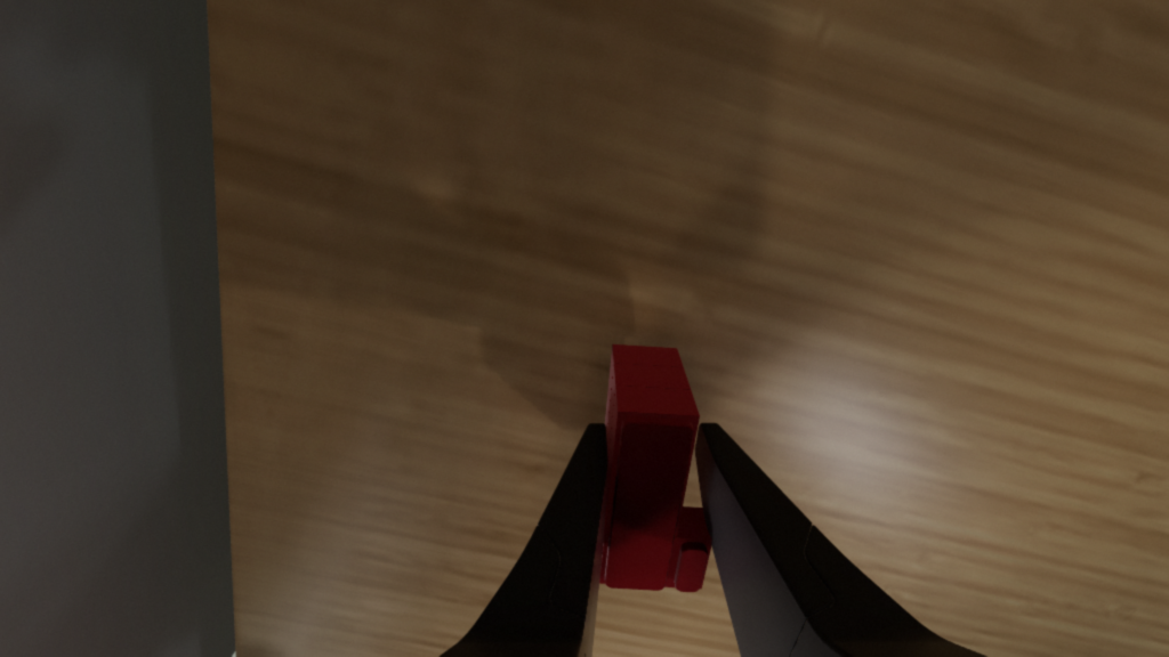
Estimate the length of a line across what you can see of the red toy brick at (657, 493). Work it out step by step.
Real span ≈ 5.5 cm
Edge pixels: (654, 590), (663, 347)
Span in the image = √((663 − 654)² + (590 − 347)²) = 243 px
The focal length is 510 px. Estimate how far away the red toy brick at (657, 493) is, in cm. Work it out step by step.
Depth = focal length × real span / span in the image = 510 × 5.5 / 243 = 11.5 cm
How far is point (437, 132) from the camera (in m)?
0.118
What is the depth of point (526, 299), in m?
0.135
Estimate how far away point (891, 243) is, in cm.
12.9
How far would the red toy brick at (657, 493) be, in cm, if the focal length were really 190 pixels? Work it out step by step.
Depth = focal length × real span / span in the image = 190 × 5.5 / 243 = 4.3 cm
